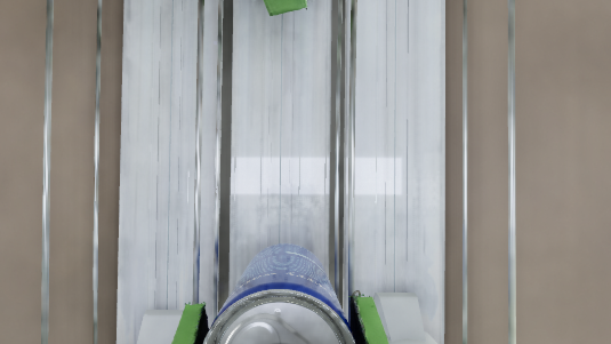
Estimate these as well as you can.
The surface at <501, 96> is how far from the camera (centimetres)?
=> 29.0 cm.
In this image, which is closer: the surface at <192, 321> or the surface at <227, 268>?
=> The surface at <192, 321>.
Measure how far the surface at <523, 126> and the surface at <557, 58> are from each other. In centimetres, please.
=> 5.2 cm.
For this image, determine the depth of the surface at <557, 58>. In centimetres, please.
=> 29.2 cm.
